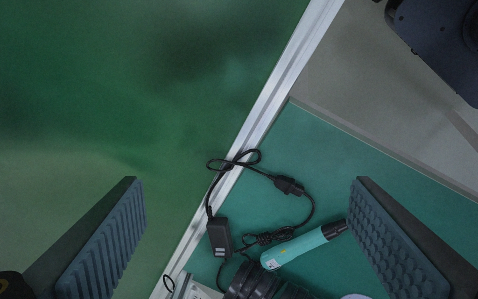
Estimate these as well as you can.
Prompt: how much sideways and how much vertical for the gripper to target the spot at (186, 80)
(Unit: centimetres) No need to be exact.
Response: 10 centimeters left and 0 centimeters up

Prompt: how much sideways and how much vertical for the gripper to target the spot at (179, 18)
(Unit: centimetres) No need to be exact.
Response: 10 centimeters left and 10 centimeters up

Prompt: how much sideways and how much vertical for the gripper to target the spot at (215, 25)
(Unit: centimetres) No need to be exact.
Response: 4 centimeters left and 9 centimeters up

